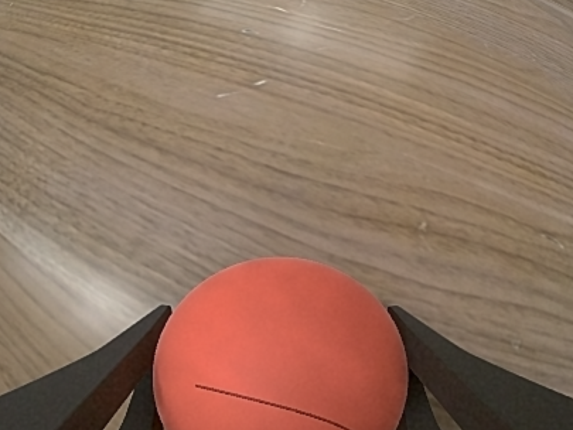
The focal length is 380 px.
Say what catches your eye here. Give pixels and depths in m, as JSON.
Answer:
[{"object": "orange-red ball", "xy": [248, 388], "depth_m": 0.062}]

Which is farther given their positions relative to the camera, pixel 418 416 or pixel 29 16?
pixel 29 16

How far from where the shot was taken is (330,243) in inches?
5.54

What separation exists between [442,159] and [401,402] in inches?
4.38

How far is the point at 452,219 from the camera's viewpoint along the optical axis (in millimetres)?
145

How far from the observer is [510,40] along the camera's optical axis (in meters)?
0.18

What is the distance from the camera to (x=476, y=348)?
0.13 metres

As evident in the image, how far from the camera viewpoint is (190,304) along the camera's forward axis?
79 millimetres

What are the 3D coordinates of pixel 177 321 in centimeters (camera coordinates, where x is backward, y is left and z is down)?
(-7.8, 2.3, 2.3)

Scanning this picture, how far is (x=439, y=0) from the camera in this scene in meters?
0.19

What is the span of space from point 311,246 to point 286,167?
3.4 cm

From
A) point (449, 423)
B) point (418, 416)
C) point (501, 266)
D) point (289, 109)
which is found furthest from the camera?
point (289, 109)

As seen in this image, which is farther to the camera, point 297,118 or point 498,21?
point 498,21

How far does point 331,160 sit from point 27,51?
18.2 cm

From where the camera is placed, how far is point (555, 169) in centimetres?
15.5

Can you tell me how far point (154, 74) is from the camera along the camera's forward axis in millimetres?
166

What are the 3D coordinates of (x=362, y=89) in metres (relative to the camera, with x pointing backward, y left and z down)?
(-0.166, -0.035, -0.056)

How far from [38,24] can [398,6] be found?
0.716 feet
